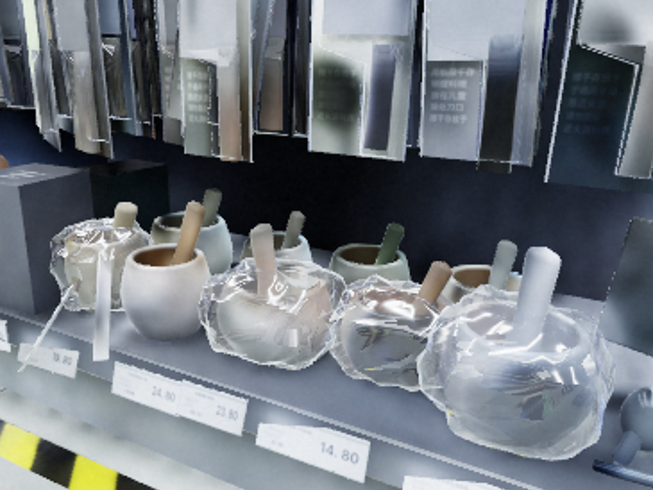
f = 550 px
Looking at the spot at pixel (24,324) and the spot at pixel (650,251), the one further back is the spot at pixel (24,324).
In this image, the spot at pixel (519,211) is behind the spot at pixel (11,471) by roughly 20.7cm.
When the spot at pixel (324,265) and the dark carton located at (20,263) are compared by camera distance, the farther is the spot at pixel (324,265).
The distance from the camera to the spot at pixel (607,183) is 49.2cm.
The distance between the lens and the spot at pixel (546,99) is 81.0cm.
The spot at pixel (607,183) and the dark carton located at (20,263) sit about 69.4cm from each other.
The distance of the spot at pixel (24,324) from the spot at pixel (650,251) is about 73.6cm.
